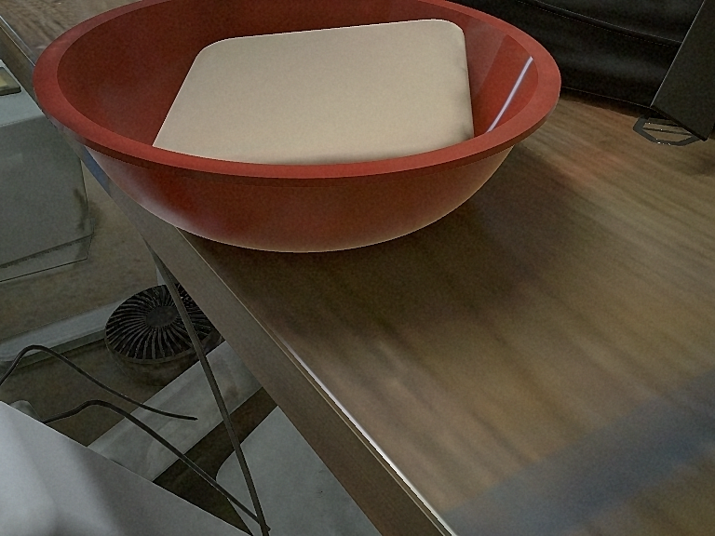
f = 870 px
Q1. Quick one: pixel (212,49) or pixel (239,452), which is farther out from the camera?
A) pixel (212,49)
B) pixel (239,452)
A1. B

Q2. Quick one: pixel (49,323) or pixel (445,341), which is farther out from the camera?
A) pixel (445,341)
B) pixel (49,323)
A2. B

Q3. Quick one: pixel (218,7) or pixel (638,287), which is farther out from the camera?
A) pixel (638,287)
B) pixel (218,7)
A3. B

